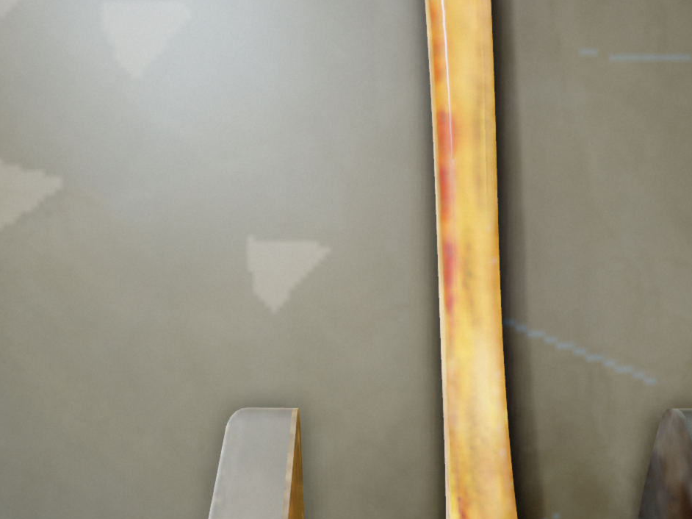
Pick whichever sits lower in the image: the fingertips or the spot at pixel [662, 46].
the fingertips

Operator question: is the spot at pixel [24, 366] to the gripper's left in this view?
yes

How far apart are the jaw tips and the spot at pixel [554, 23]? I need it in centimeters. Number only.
6.4

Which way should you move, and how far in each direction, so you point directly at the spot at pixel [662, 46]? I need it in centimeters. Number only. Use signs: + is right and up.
3.0, 3.0

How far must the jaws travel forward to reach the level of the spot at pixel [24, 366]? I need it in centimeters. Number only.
2.8

